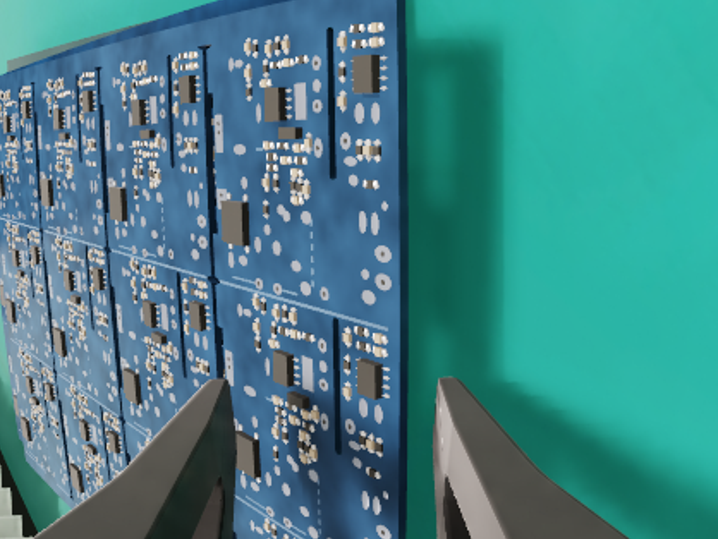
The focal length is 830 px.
Prompt: Relative to the camera, is the blue circuit board panel at 91,258 nearer than the point at 322,62? Reply YES or NO.
Response: NO

Prompt: If I'm looking through this camera, how far away is the point at 9,153? I need it in cm. Round it. Number only.
Response: 24

Prompt: the point at 301,299 further than 7 cm from cam
Reply YES or NO.
Response: YES

Prompt: As seen in the photo, which lies farther from the camera: the point at 93,181 or the point at 383,229?
Response: point at 93,181

Prompt: Could you estimate how far the point at 334,304 is from the camera? I need it in cm. Round it. Number only.
Response: 12

Prompt: Guess how far the point at 334,100 is from the lens. I need it in cm. Round it. Number only.
Response: 12

